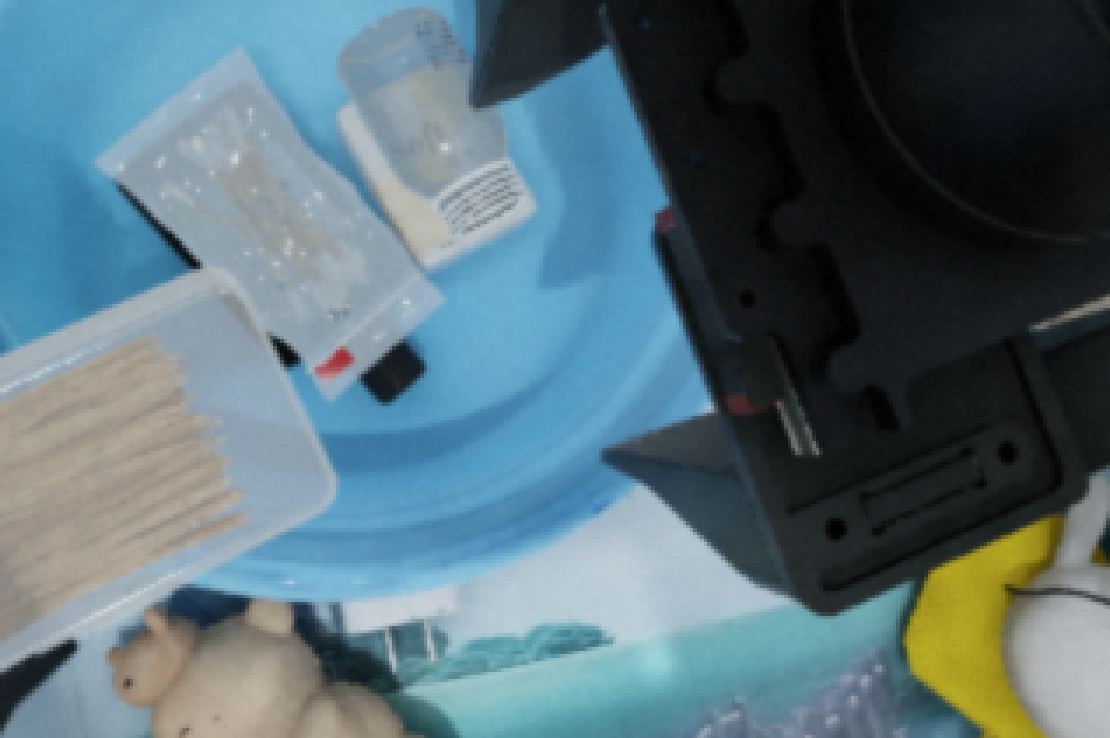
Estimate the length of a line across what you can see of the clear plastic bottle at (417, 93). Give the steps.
Physical size ≈ 7.8 cm
Opposite edges: (375, 21), (494, 223)
Size in the image = √((494 − 375)² + (223 − 21)²) = 234 px
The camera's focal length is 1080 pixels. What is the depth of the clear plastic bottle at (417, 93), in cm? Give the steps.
Depth = focal length × physical size / size in the image = 1080 × 7.8 / 234 = 36.0 cm
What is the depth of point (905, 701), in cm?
40.1
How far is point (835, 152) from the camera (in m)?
0.14
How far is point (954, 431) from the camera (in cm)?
16.1
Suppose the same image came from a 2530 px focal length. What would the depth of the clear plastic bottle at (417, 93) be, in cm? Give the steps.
Depth = focal length × physical size / size in the image = 2530 × 7.8 / 234 = 84.3 cm
